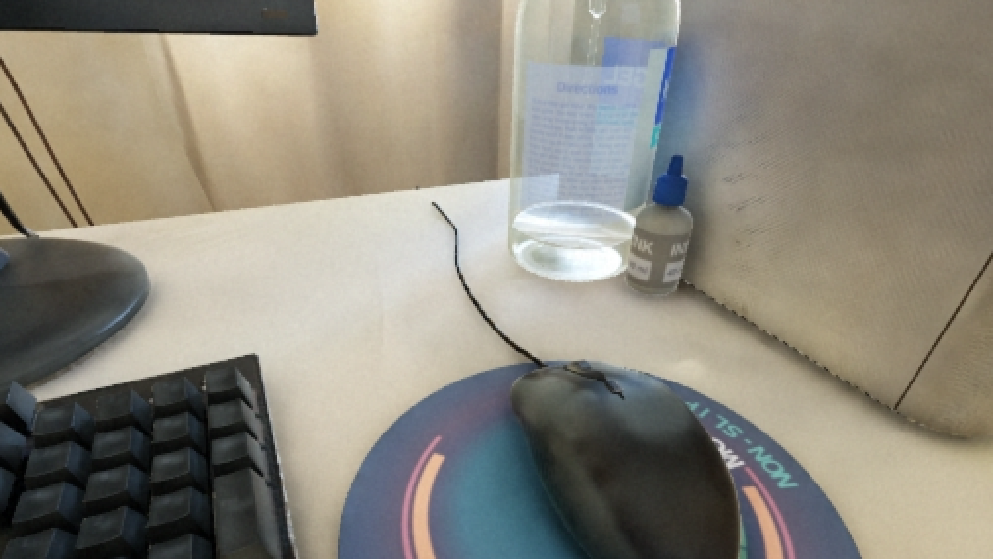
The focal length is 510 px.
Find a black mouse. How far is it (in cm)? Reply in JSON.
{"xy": [628, 514], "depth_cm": 16.4}
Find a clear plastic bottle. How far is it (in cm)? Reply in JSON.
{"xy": [625, 48], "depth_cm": 27.3}
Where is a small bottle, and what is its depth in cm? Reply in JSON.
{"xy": [660, 277], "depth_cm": 33.6}
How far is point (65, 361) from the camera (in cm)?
26.9
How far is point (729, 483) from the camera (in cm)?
17.6
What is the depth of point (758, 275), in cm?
30.2
